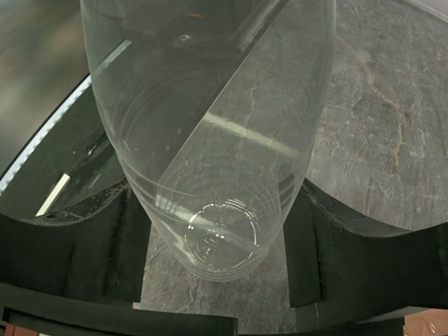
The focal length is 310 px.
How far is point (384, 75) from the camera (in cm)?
31.3
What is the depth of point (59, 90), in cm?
29.5
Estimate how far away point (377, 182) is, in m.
0.246
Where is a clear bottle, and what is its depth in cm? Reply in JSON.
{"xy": [239, 34], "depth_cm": 4.1}
